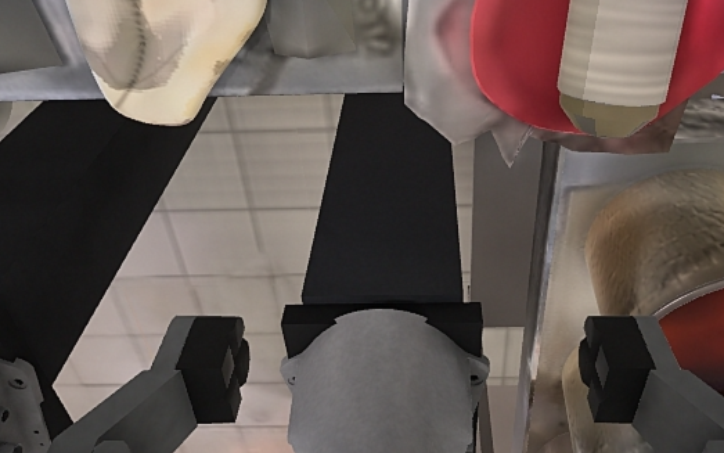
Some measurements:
* **pixel x=447, y=15 depth estimate:** 30.4 centimetres
* **range pixel x=205, y=79 to the bamboo wok brush at x=623, y=93:** 20.2 centimetres
* **d(pixel x=155, y=144, pixel x=681, y=9):** 79.3 centimetres
